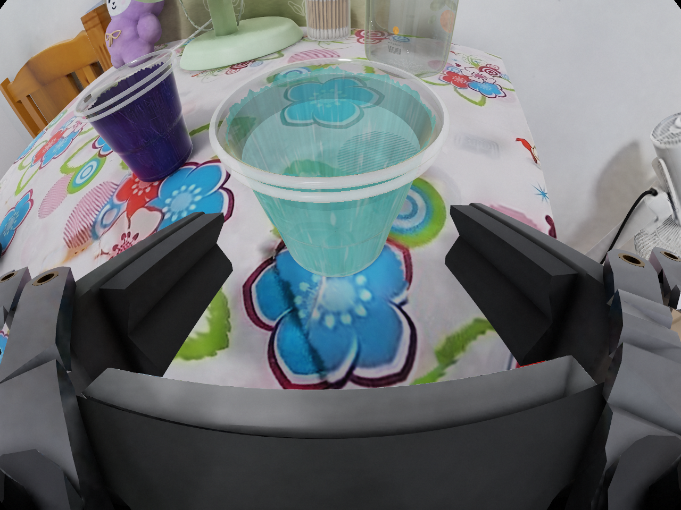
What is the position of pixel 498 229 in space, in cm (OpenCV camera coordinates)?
(4.0, -0.7, 6.6)

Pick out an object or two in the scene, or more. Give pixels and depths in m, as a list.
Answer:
- light green desk fan (210, 48): 0.269 m
- purple plastic cup (131, 116): 0.125 m
- turquoise clear plastic cup (335, 137): 0.132 m

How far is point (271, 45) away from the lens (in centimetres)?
28.3

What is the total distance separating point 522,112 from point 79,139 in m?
0.502

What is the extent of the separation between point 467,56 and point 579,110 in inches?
9.11

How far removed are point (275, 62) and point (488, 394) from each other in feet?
1.153

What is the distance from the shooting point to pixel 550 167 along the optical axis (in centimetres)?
43.9

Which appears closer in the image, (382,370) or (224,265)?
(224,265)

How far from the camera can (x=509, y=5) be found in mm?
238

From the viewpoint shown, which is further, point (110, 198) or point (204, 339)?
point (110, 198)

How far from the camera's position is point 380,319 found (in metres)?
0.128

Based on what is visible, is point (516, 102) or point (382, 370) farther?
point (516, 102)

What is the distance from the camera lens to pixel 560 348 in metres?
0.045

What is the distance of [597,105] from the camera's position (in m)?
0.296

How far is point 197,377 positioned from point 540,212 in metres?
0.222

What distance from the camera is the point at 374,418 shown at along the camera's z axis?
0.021 meters

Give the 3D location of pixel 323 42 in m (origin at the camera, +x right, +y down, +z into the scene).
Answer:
(-0.022, -0.275, 0.304)

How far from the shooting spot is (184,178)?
179 millimetres
